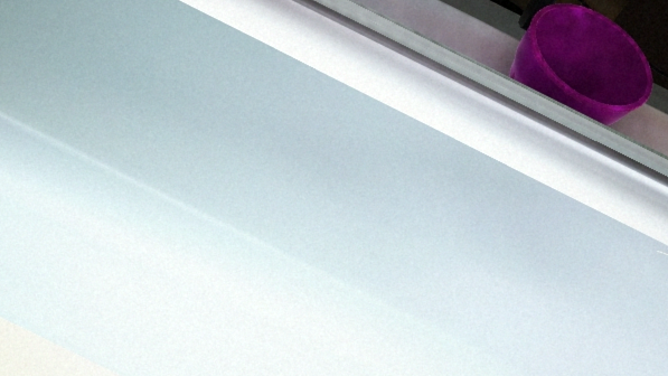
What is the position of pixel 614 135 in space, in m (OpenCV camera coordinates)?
(0.104, -0.020, 0.279)

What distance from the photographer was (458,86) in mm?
255

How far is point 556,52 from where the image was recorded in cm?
35.8

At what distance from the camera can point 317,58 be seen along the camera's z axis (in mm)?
252

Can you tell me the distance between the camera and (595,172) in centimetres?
26.1

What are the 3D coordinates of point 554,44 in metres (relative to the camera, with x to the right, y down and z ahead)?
(0.105, -0.069, 0.354)

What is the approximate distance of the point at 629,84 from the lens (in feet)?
1.12

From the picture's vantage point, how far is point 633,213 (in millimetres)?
263

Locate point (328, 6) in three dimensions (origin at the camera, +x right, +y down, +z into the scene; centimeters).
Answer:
(-0.2, -6.5, 26.1)

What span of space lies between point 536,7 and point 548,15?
4.0 centimetres

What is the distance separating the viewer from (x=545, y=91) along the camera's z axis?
31.5 cm

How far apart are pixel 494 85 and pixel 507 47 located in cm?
10.6

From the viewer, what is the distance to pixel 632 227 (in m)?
0.26

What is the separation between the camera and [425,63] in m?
0.26
